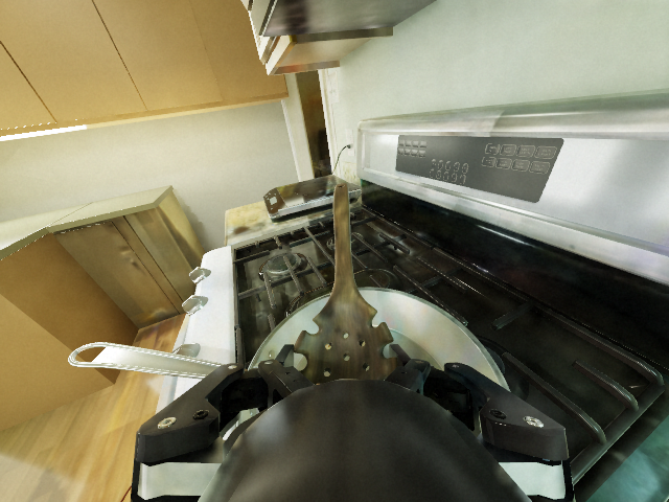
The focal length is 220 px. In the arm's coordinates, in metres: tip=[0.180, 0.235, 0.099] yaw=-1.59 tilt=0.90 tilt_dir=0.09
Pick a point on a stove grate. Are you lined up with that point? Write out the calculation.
Stove grate: pixel (607, 438)
Going straight down, the gripper lands at: (355, 419)
Gap right in the image ≈ 0.243 m
Gap up in the image ≈ -0.022 m
Image right, in the arm's axes = (cos(yaw), sin(yaw)) = (cos(-1.59), sin(-1.59)) = (-0.019, -1.000)
Image up, in the arm's axes = (-sin(yaw), cos(yaw)) = (1.000, -0.019)
Move = gap right × image right + gap up × image up = 0.243 × (-0.019, -1.000) + (-0.022) × (1.000, -0.019) = (-0.027, -0.243) m
Target = tip + move = (0.180, 0.235) + (-0.027, -0.243) = (0.153, -0.008) m
Length of the move = √((-0.027)² + (-0.243)²) = 0.244 m
Lined up (within 0.02 m)? 0.244 ≥ 0.02, so no
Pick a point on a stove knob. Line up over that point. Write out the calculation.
Stove knob: pixel (187, 305)
Going straight down, the gripper lands at: (355, 419)
Gap right in the image ≈ -0.329 m
Gap up in the image ≈ 0.219 m
Image right, in the arm's axes = (cos(yaw), sin(yaw)) = (cos(-1.59), sin(-1.59)) = (-0.019, -1.000)
Image up, in the arm's axes = (-sin(yaw), cos(yaw)) = (1.000, -0.019)
Move = gap right × image right + gap up × image up = -0.329 × (-0.019, -1.000) + 0.219 × (1.000, -0.019) = (0.225, 0.325) m
Target = tip + move = (0.180, 0.235) + (0.225, 0.325) = (0.405, 0.560) m
Length of the move = √(0.225² + 0.325²) = 0.395 m
Lined up to begin with (within 0.02 m)? 0.395 ≥ 0.02, so no
